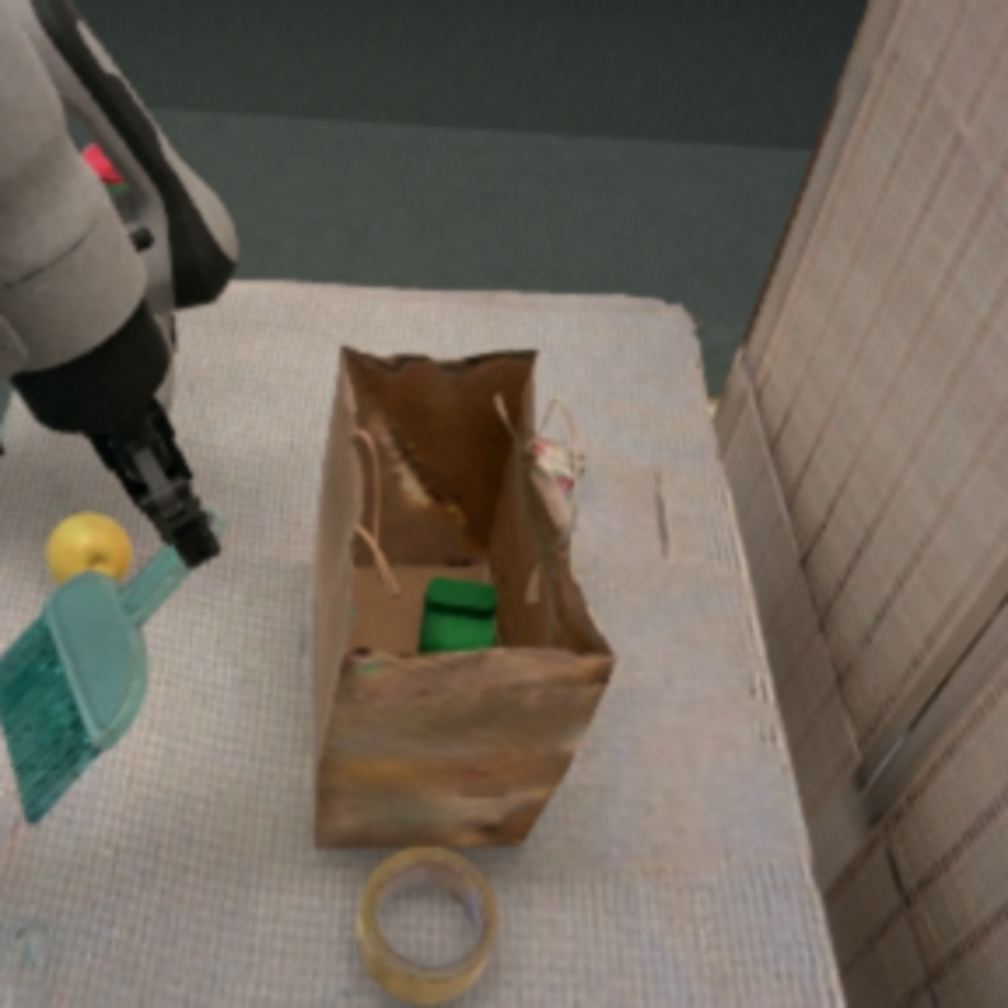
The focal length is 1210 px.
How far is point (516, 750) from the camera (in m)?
0.821
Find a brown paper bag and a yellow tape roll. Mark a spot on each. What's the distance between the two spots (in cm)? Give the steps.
Brown paper bag: pixel (390, 743), depth ≈ 81.5 cm
Yellow tape roll: pixel (397, 869), depth ≈ 88.4 cm
Difference in the image plane ≈ 10.6 cm
Depth difference = 88.4 - 81.5 = 6.9 cm
Straight-line distance = √(difference in the image plane² + depth difference²) = √(10.6² + 6.9²) = 12.6 cm
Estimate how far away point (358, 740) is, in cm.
81.4
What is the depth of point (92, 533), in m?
1.045
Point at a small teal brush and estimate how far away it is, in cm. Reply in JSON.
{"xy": [92, 666], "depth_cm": 69.3}
